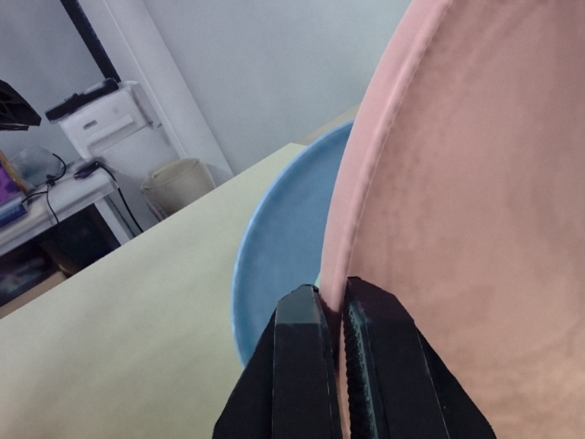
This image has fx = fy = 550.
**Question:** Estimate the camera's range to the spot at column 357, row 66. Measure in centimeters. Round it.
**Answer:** 105cm

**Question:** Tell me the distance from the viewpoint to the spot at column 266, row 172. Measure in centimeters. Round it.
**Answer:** 88cm

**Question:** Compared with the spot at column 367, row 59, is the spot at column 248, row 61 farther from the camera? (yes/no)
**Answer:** yes

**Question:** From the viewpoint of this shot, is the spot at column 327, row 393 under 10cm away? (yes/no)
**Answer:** yes

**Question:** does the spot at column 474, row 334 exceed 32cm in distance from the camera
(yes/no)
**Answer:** no

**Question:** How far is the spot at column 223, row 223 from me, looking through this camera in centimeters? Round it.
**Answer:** 77cm

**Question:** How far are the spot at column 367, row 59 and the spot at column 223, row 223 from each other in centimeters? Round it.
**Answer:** 45cm

